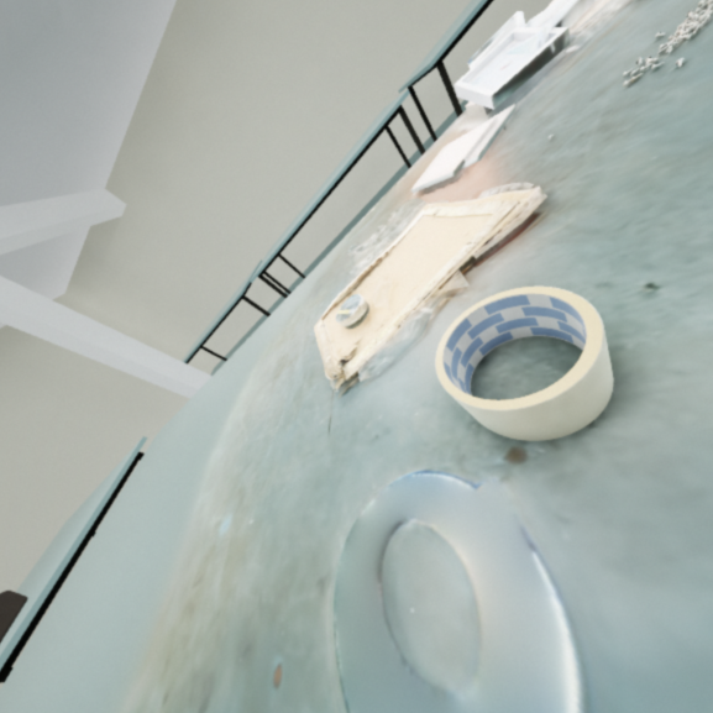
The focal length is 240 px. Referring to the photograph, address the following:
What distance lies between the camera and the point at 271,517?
0.277 m

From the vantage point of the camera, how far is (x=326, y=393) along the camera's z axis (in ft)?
1.109

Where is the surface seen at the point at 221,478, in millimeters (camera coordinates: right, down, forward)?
(-243, 223, 430)

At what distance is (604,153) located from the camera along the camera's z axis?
223 mm

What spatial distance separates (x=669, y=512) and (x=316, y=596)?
225 millimetres

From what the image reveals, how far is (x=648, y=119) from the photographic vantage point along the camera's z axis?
0.210 metres

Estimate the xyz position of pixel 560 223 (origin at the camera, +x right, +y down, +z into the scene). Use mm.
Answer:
(188, -122, 216)

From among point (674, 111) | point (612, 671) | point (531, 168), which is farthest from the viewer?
point (531, 168)

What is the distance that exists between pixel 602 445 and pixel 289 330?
2.001ft

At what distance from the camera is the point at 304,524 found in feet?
0.771

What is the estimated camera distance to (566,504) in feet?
0.390

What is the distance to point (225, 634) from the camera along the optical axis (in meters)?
0.230

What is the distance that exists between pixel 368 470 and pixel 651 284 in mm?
239

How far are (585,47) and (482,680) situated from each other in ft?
2.367

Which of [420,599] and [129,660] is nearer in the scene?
[420,599]

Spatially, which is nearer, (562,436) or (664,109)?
(562,436)

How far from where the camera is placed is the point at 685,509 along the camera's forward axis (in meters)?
0.095
